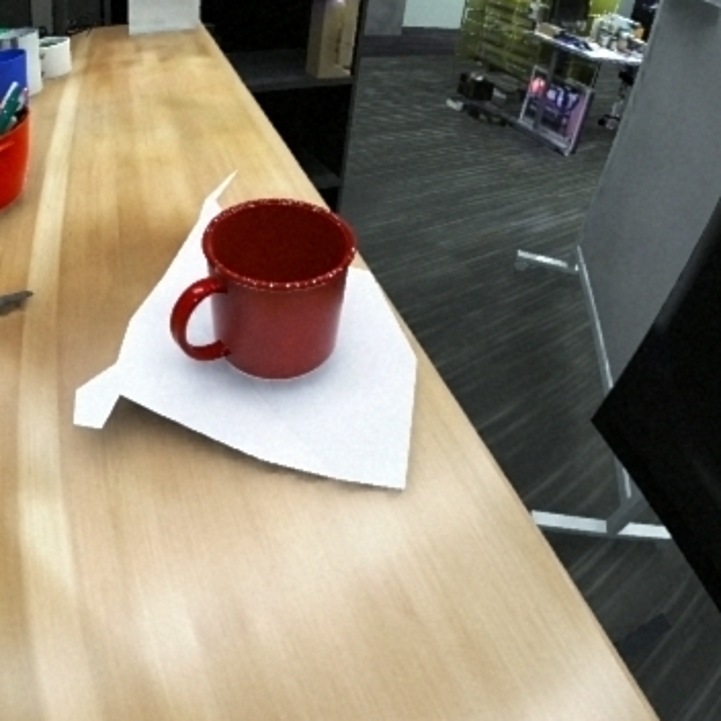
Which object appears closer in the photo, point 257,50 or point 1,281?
point 1,281

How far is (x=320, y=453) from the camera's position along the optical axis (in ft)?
0.957

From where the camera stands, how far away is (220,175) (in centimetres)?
49.3

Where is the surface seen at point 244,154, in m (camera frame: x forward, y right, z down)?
(0.529, -0.125, -0.219)

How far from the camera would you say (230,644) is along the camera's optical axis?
0.710 feet

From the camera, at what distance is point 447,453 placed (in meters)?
0.307

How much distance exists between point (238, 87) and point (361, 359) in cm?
54.4

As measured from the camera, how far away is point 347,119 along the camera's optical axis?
1900 millimetres

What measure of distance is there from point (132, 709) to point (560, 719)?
19.4cm

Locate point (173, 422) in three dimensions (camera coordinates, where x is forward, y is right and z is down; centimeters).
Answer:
(29.4, -10.8, 3.8)

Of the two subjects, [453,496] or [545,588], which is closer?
[545,588]

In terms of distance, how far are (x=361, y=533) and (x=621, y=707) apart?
167 mm

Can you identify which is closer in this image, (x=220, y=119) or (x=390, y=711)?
(x=390, y=711)

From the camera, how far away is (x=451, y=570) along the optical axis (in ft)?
0.842

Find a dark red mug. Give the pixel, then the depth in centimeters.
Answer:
(269, 289), 26.1 centimeters

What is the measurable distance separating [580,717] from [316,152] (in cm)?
228.3

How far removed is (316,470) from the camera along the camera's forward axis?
0.925 ft

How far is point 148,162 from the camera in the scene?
1.626ft
